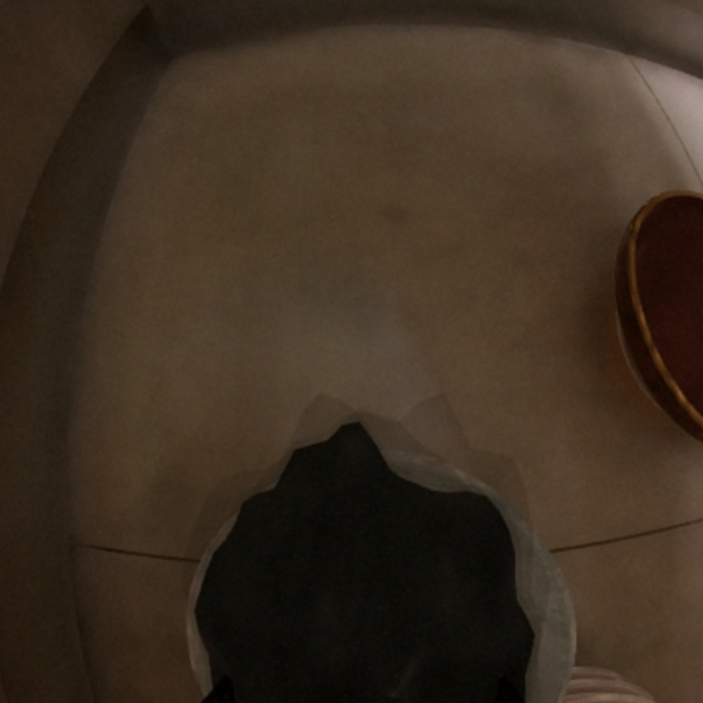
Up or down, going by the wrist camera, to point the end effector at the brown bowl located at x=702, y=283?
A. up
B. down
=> A. up
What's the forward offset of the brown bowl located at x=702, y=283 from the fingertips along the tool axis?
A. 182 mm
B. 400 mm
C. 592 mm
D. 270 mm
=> A. 182 mm
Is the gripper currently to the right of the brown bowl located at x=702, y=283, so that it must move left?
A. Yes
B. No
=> B. No
